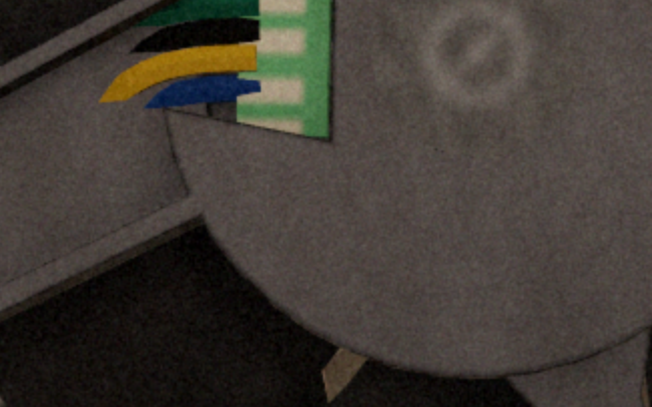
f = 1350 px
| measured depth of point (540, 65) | 7 centimeters. |
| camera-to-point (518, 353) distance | 7 centimeters. |
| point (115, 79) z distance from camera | 7 centimeters. |
